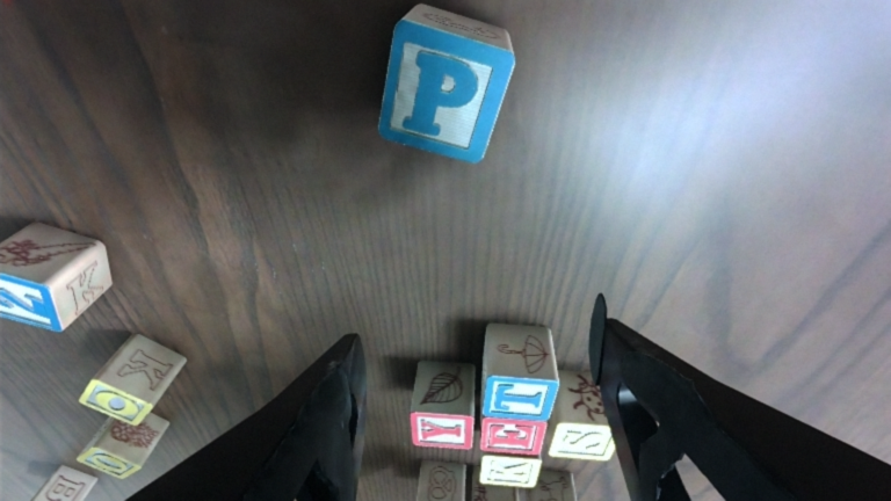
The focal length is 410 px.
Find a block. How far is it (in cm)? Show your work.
Pixel: (142, 378)
Edge pixels: (107, 361), (159, 398)
Size in the image = √((159 − 107)² + (398 − 361)²) = 64 px
True size ≈ 3.0 cm
Distance from the camera = focal length × true size ÷ size in the image = 410 × 3.0 ÷ 64 = 19.2 cm
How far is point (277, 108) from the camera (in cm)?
14.2
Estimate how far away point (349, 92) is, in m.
0.137
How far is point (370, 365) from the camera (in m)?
0.224
